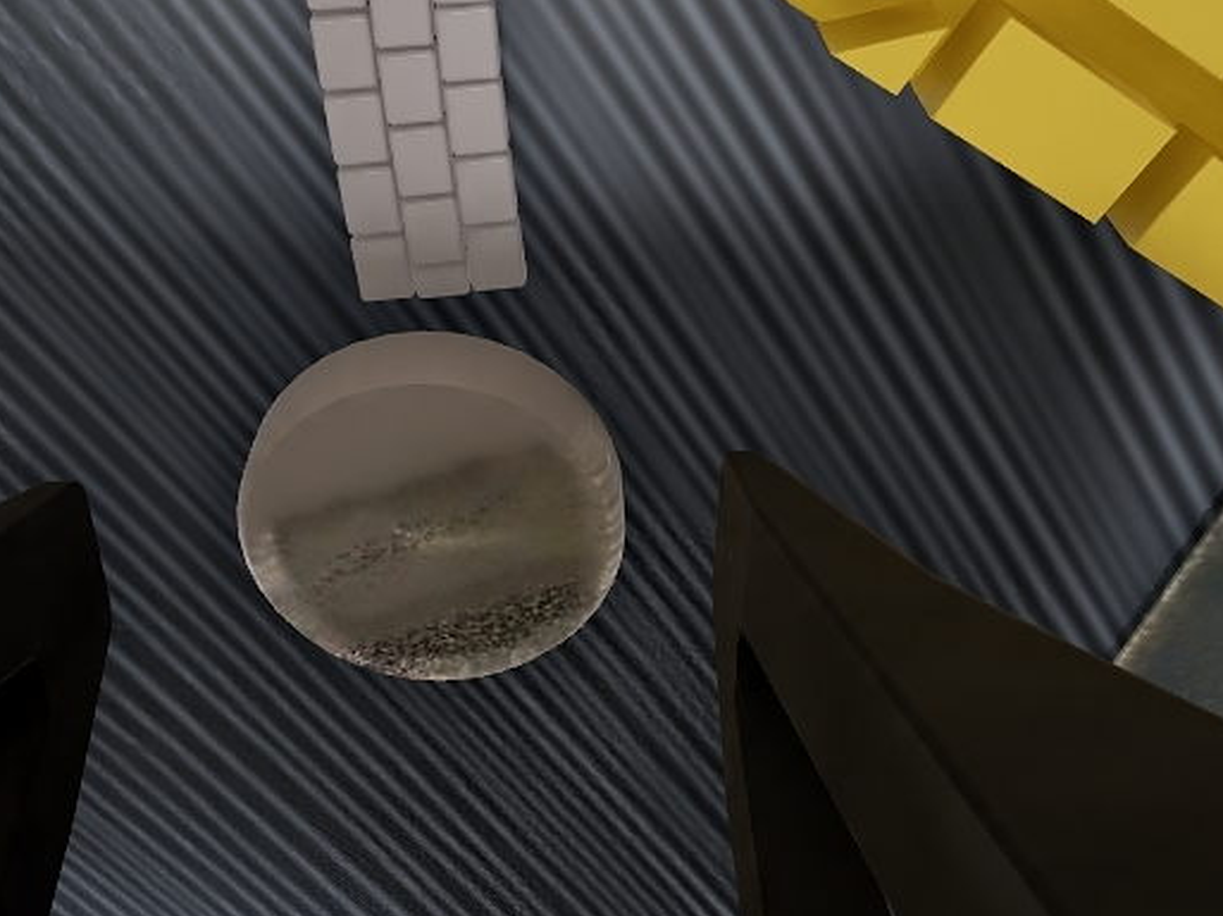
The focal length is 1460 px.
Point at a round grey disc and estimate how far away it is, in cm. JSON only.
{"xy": [418, 494], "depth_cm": 11.7}
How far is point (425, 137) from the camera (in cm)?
10.5
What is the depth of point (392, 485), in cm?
11.7
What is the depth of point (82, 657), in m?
0.110
